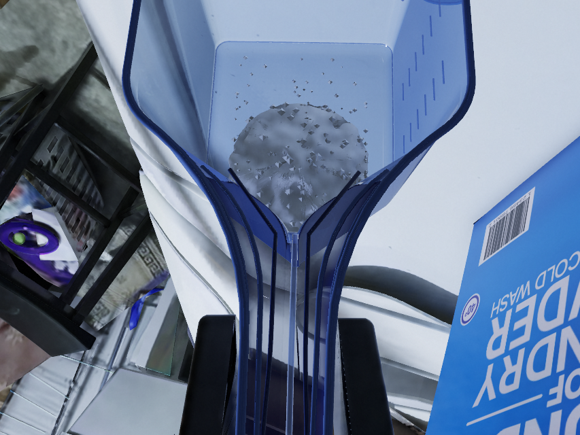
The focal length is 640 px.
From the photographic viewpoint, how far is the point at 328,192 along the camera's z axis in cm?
17.7

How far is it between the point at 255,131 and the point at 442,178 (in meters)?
0.188

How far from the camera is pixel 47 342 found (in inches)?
67.45

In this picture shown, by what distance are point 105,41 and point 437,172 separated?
0.793ft

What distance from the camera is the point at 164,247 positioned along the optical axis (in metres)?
0.664

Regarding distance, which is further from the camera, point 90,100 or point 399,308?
point 90,100

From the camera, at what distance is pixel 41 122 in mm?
1625

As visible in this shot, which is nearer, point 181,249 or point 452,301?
point 452,301

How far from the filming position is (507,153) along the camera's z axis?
319 millimetres

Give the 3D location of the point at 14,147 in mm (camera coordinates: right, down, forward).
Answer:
(-804, -204, 1865)

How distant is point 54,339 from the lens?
1676mm

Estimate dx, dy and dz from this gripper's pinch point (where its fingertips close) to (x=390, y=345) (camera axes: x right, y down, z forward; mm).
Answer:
(77, 73, 366)

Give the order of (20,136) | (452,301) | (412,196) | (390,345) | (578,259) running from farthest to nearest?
(20,136) > (390,345) > (452,301) > (412,196) > (578,259)

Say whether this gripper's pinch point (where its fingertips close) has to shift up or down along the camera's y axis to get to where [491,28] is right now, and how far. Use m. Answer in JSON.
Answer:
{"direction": "up", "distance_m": 0.104}

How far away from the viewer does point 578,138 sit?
0.966 ft

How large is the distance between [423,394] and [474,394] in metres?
0.344

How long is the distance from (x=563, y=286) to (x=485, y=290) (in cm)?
6.5

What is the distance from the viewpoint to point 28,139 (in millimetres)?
1621

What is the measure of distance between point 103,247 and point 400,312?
1.665 metres

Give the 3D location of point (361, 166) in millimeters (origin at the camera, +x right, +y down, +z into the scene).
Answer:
(20, -14, 182)

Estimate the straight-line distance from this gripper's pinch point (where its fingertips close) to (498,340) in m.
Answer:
0.177

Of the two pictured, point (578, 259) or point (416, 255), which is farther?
point (416, 255)

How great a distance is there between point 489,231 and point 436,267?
7.9cm

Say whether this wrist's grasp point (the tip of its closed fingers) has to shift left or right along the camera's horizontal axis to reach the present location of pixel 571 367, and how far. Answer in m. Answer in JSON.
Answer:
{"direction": "right", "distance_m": 0.095}

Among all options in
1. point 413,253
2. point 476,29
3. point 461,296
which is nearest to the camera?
point 476,29

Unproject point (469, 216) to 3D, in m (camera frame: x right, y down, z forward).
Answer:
(0.102, -0.001, 0.365)

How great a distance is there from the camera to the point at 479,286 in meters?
0.319
